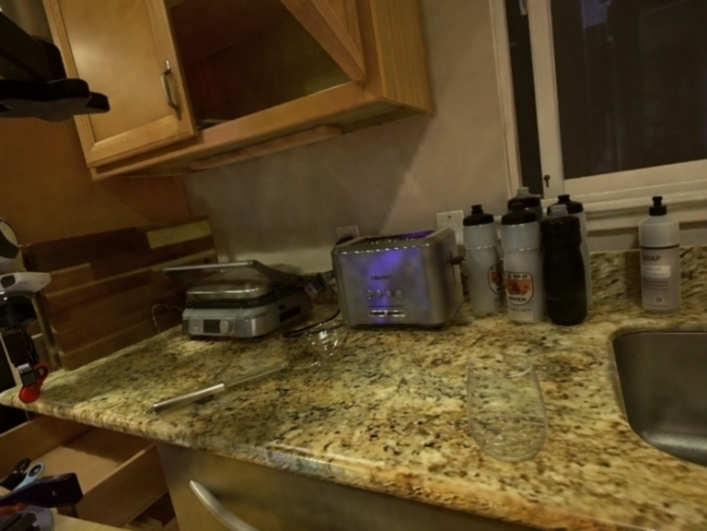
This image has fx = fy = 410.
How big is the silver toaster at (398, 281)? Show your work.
Actual size ~ 27.9 cm
Edges: (337, 289), (460, 275)
Apparent size = sqrt((460 - 337)**2 + (289 - 275)**2) = 124 px
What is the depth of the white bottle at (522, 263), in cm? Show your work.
Actual size ~ 19.6 cm
Edges: (519, 224), (528, 322)
Apparent size = sqrt((528 - 519)**2 + (322 - 224)**2) = 98 px
Depth = focal length * actual size / apparent size = 410 * 19.6 / 98 = 82.0 cm
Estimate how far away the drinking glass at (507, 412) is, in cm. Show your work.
Actual size ~ 11.8 cm
Edges: (507, 350), (507, 462)
Apparent size = 462 - 350 = 112 px
Depth = focal length * actual size / apparent size = 410 * 11.8 / 112 = 43.2 cm
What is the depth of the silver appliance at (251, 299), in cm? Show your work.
Actual size ~ 33.9 cm
Edges: (186, 296), (312, 302)
Apparent size = sqrt((312 - 186)**2 + (302 - 296)**2) = 126 px
Depth = focal length * actual size / apparent size = 410 * 33.9 / 126 = 110.3 cm
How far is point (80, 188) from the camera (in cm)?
113.4
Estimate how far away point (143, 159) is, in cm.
104.2
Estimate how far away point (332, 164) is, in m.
1.13
